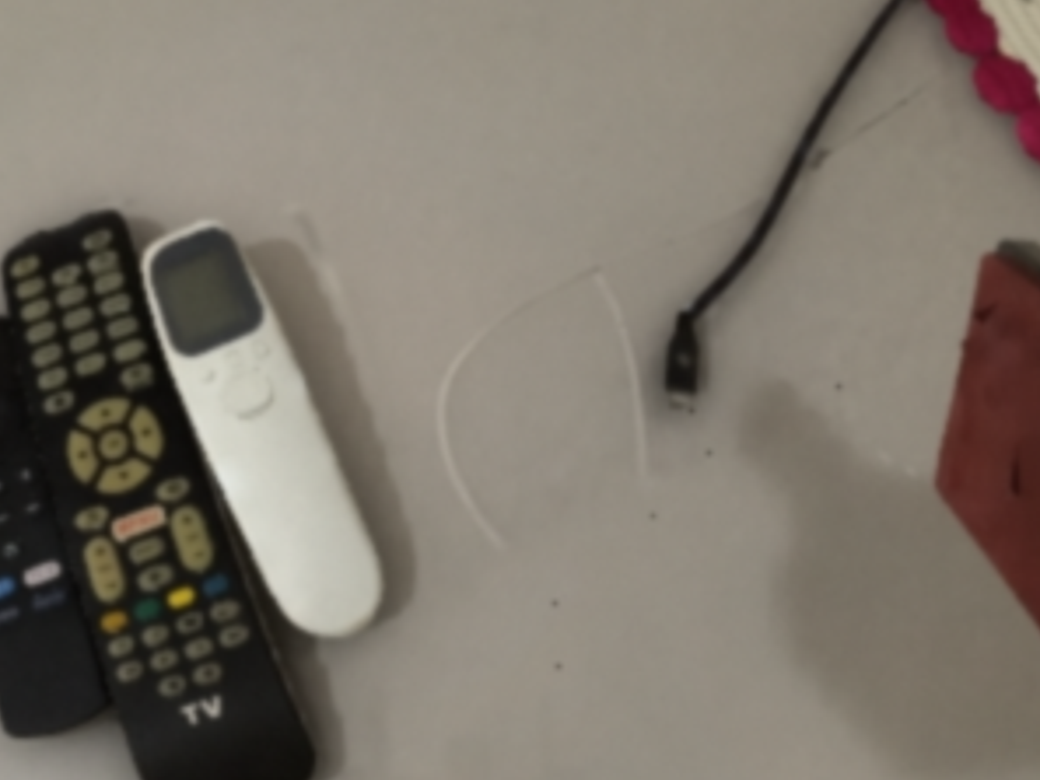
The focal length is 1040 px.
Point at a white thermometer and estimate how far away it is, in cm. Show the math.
Location: (201, 337)
Edges: (175, 231), (347, 632)
Size in pixels = √((347 − 175)² + (632 − 231)²) = 436 px
Physical size ≈ 13.7 cm
Distance from the camera = focal length × physical size / size in pixels = 1040 × 13.7 / 436 = 32.7 cm
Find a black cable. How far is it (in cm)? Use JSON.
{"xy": [681, 376], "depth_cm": 33.2}
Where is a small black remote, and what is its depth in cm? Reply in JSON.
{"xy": [33, 575], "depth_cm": 29.9}
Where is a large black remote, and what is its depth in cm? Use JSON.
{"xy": [152, 543], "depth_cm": 30.0}
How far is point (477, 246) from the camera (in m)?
0.364
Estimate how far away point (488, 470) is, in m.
0.330
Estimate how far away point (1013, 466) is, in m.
0.067
